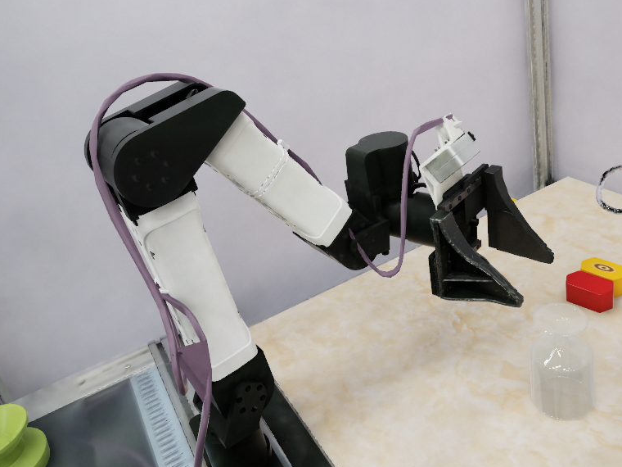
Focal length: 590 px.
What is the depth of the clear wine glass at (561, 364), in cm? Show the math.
Physical size ≈ 12.8 cm
Endpoints: (561, 303), (561, 420)
Apparent size = 420 − 303 = 117 px
Distance = focal length × physical size / apparent size = 590 × 12.8 / 117 = 64.5 cm
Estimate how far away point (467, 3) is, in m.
1.025
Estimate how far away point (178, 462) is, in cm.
68.7
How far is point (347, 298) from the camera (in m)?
0.928
